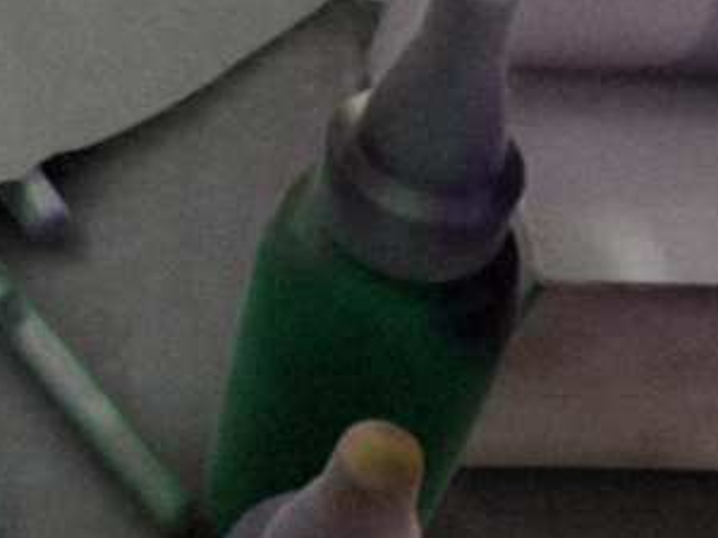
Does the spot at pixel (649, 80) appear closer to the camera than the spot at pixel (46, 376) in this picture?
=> No.
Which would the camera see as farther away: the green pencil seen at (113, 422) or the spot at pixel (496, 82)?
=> The green pencil seen at (113, 422).
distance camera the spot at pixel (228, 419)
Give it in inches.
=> 7.7 inches.
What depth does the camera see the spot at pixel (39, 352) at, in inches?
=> 8.9 inches.
